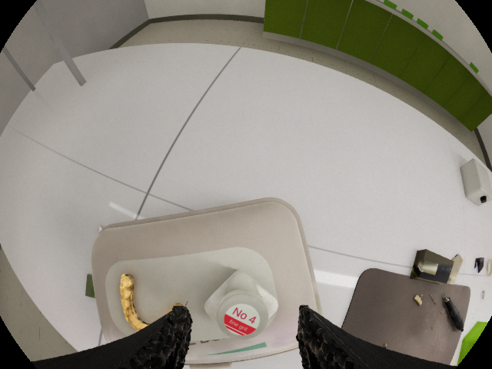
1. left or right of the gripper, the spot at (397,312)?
right
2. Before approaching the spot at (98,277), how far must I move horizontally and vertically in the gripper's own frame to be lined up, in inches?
left by 6 inches, then down by 2 inches
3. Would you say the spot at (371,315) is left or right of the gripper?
right
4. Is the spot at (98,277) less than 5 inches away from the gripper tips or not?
no
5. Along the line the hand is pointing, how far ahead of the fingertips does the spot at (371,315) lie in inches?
about 5 inches
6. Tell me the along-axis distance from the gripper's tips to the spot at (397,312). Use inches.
about 5 inches
